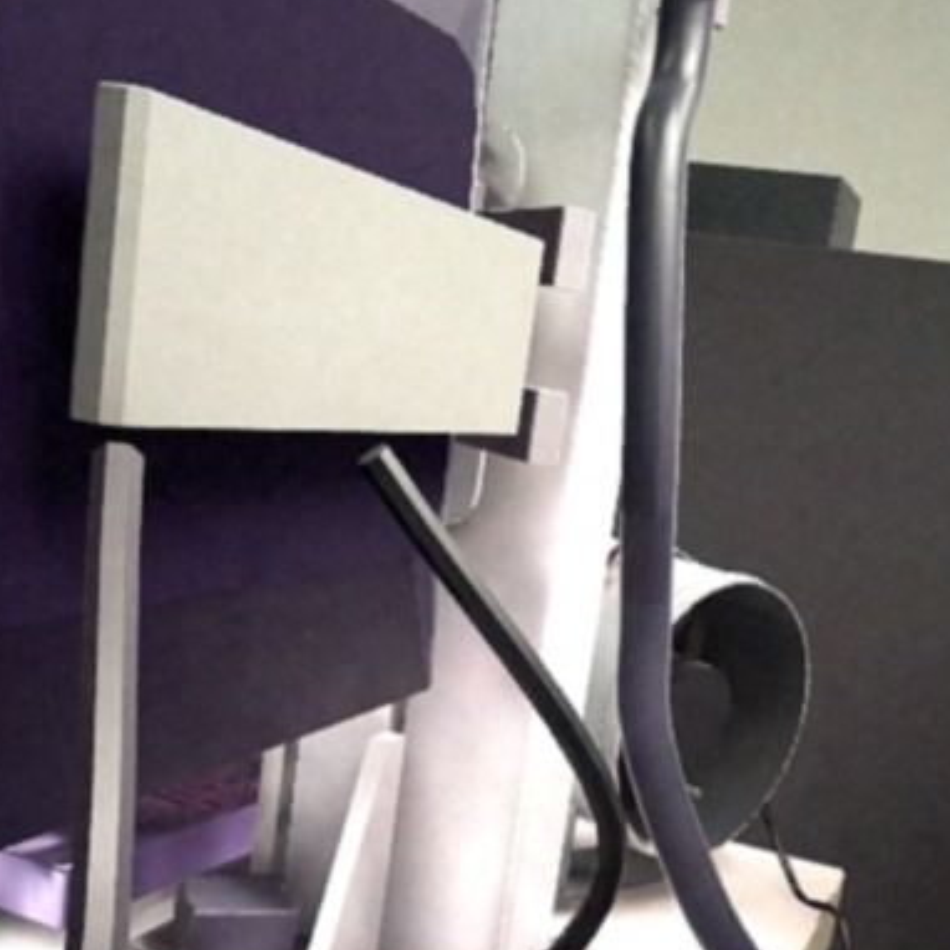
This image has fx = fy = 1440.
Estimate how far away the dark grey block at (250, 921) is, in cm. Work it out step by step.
Real span ≈ 5.4 cm
Edge pixels: (174, 921), (298, 921)
Span in pixels = 298 - 174 = 124 px
Depth = focal length · real span / span in pixels = 1440 · 5.4 / 124 = 62.7 cm
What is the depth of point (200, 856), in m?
0.684
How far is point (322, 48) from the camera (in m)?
0.352
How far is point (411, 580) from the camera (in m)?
0.458
